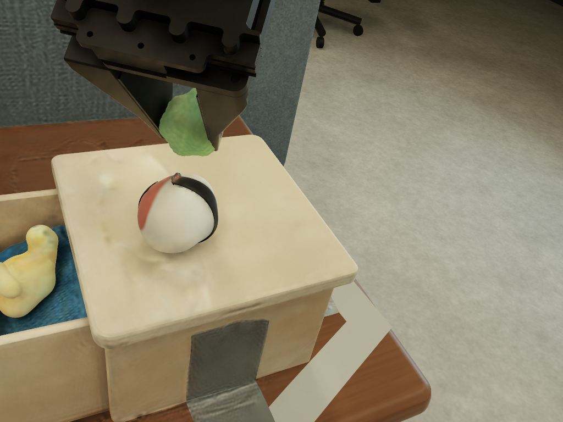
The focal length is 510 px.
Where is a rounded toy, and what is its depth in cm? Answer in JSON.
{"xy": [177, 203], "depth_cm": 25.5}
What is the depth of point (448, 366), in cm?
120.2
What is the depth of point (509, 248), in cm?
159.4
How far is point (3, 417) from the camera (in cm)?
27.1
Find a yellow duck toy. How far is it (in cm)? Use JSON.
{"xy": [33, 279], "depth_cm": 28.7}
